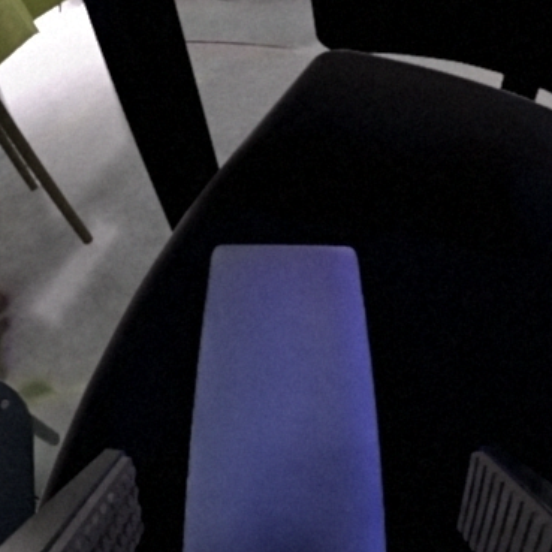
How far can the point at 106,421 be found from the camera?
5.16 inches

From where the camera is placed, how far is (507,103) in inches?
11.88

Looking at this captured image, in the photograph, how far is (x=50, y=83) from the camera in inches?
58.17

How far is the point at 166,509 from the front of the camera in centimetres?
11.2

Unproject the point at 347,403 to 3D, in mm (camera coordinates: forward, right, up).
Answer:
(119, 22, -38)

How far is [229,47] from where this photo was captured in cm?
158.7

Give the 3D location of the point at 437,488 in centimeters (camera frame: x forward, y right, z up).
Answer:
(11.6, 5.4, -6.9)

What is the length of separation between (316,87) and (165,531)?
29.3cm

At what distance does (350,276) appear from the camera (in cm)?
15.0

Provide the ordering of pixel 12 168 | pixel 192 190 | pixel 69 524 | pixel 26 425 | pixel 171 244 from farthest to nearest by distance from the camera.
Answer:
pixel 12 168
pixel 26 425
pixel 192 190
pixel 171 244
pixel 69 524

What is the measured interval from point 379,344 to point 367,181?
99 millimetres

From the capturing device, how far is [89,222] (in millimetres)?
883

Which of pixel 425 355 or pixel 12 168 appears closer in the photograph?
pixel 425 355

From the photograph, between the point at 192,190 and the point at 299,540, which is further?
the point at 192,190

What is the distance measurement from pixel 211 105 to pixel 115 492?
4.271 feet

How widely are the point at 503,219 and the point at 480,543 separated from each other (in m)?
0.178

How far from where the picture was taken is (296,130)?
0.245m

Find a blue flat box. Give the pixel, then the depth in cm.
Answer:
[253, 439], 11.2 cm
